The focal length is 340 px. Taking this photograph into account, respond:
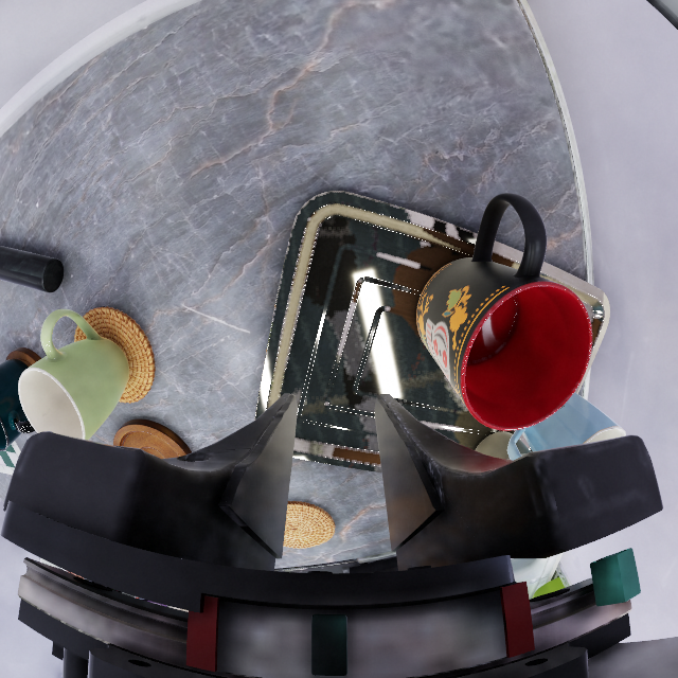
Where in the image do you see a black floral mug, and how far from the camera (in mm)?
(488, 329), 286 mm

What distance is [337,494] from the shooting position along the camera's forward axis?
14.49 inches

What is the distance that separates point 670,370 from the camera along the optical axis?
225 mm

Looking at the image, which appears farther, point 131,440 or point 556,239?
point 131,440

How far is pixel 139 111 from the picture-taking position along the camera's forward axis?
0.712 feet

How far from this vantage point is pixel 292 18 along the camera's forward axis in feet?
0.639

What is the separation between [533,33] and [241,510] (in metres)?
0.473

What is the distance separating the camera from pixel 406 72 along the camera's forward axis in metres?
0.218

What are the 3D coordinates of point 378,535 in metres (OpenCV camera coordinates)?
(0.054, 0.268, 0.401)

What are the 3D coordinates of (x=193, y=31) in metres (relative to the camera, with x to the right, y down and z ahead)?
(-0.132, -0.279, 0.192)

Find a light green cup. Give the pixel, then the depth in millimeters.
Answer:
[81,402], 203 millimeters

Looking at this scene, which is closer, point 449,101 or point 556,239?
point 449,101

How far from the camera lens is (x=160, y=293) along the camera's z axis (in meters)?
0.279

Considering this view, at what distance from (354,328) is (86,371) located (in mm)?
236

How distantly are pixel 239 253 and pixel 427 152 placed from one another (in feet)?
0.594

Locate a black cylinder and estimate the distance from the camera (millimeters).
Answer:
(33, 277), 229 millimeters

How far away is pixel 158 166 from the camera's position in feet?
0.782

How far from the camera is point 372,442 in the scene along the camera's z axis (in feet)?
1.112

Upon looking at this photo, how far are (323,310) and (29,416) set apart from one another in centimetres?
29.2
